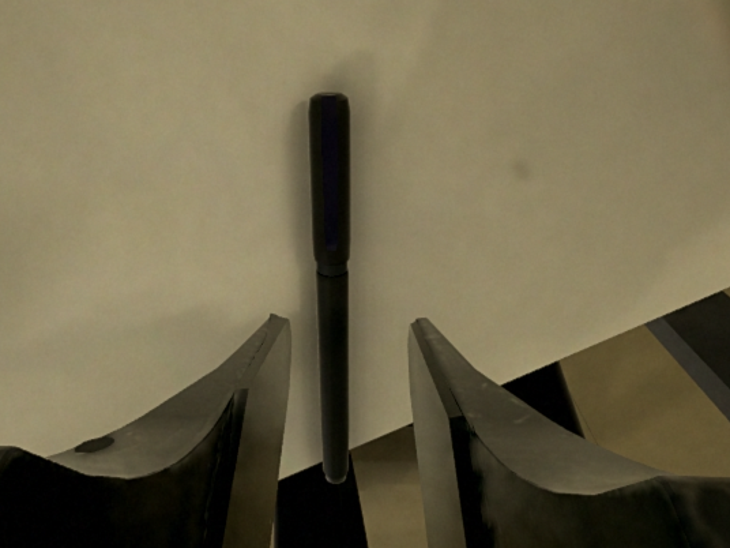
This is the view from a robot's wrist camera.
jaw tip to the spot at pixel [323, 498] distance (centimeters): 40.0
end effector to the black cylinder axial (centimeters): 2.9
L/R offset from the gripper to the black cylinder (centimeters): 0.4 to the left
